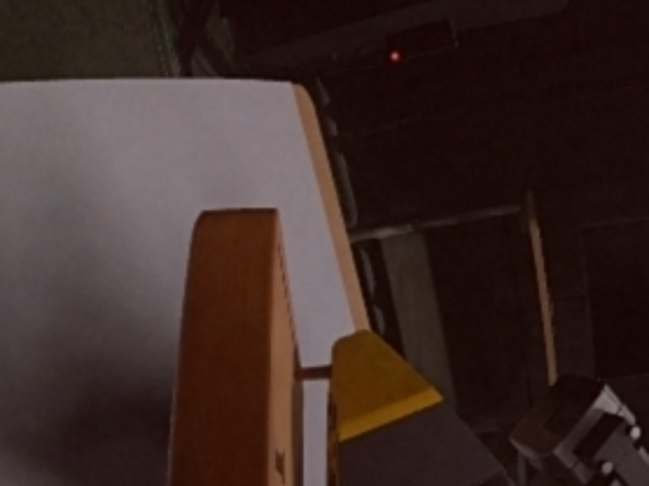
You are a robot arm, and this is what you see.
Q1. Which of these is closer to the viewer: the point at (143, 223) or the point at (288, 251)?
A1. the point at (143, 223)

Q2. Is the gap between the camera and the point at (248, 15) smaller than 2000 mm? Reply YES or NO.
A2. YES

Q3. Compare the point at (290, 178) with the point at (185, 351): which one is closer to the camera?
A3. the point at (185, 351)

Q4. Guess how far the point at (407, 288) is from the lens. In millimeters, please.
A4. 1848 mm

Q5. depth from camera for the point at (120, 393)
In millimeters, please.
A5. 213 mm

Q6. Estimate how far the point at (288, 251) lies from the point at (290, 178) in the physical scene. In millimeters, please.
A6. 58 mm

